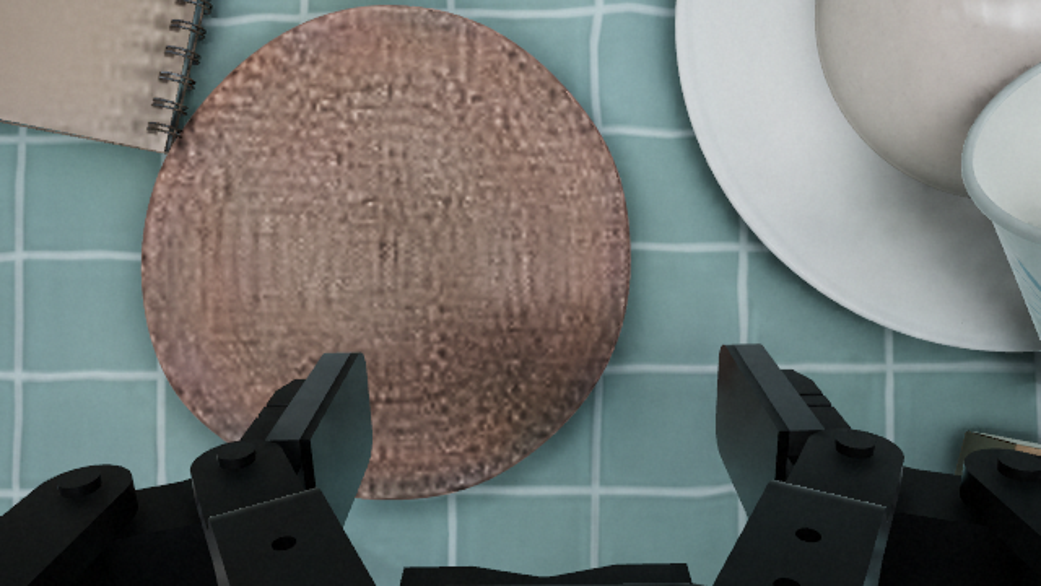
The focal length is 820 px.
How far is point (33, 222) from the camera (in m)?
0.27
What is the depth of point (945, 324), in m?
0.25
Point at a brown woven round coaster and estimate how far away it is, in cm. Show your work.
Pixel: (426, 246)
Edge pixels: (168, 153), (614, 345)
Size in pixels = √((614 − 168)² + (345 − 153)²) = 486 px
Actual size ≈ 15.6 cm
Depth = focal length × actual size / size in pixels = 820 × 15.6 / 486 = 26.3 cm
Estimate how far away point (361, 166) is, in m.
0.26
